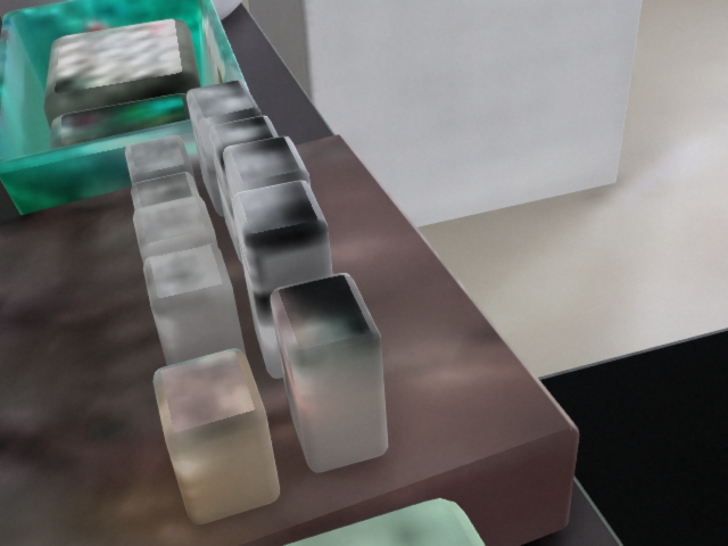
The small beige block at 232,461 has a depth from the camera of 18 centimetres.
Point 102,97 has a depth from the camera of 35 centimetres.
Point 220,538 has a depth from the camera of 19 centimetres.
